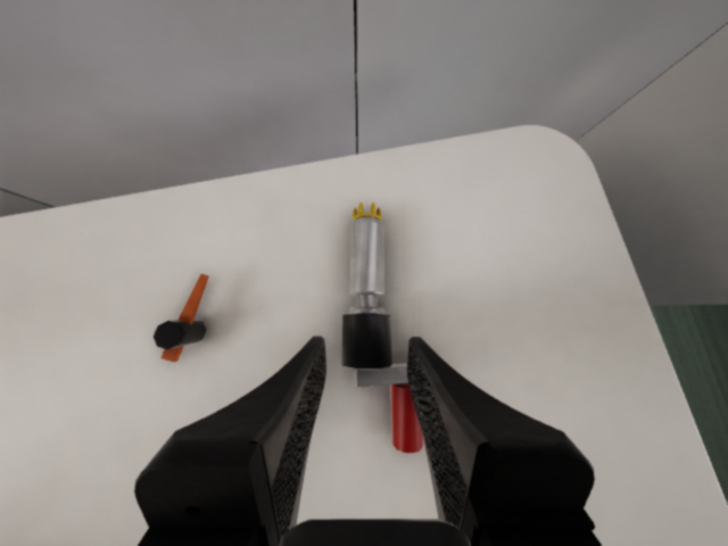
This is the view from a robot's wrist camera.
Q: The spot at (543, 98), left or right of the fingertips, and how much? A rough figure will do. Use a full sentence.
A: The horizontal offset in the image from the tool tip to the spot at (543, 98) is 0.23 m to the right.
Q: The spot at (567, 274), left or right of the fingertips, and how much? A rough figure will do. Use a full sentence.
A: The horizontal offset in the image from the tool tip to the spot at (567, 274) is 0.14 m to the right.
Q: The spot at (598, 361), left or right of the fingertips, and how much? A rough figure will do. Use a full sentence.
A: The horizontal offset in the image from the tool tip to the spot at (598, 361) is 0.15 m to the right.
